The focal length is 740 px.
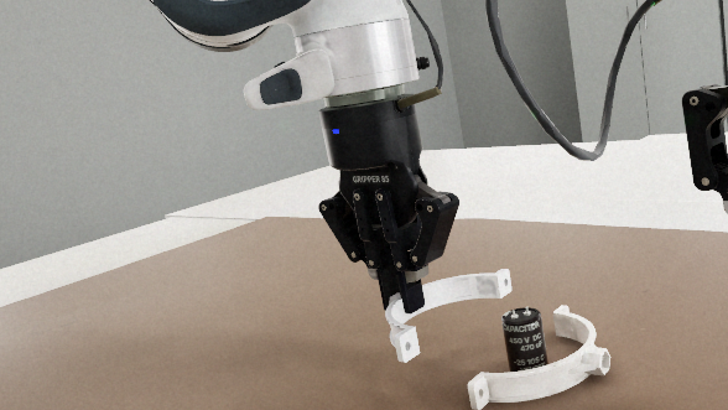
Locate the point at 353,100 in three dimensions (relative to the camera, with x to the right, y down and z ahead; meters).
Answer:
(-0.007, -0.076, 0.556)

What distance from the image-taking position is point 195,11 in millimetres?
512

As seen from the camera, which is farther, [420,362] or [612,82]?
[420,362]

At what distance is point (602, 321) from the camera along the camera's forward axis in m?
0.61

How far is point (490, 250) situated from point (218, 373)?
1.173 feet

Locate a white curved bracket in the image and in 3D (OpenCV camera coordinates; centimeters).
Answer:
[440,296], at (6.5, 7.8, 62.6)

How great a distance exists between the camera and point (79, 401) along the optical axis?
676mm

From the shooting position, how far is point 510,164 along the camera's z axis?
1483 millimetres

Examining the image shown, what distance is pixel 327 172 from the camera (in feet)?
6.01

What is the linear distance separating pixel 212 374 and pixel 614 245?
446mm

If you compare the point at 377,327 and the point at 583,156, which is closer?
the point at 583,156

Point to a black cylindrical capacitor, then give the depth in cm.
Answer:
(530,343), 53.5 cm

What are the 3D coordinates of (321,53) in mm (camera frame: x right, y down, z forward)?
(-29, -107, 540)

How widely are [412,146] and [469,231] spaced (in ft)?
1.42

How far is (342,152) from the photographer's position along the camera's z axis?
56.5 cm

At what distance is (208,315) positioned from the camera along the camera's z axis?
0.84m

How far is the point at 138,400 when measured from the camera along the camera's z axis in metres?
0.65

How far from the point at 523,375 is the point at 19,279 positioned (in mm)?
1036

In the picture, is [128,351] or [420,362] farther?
[128,351]
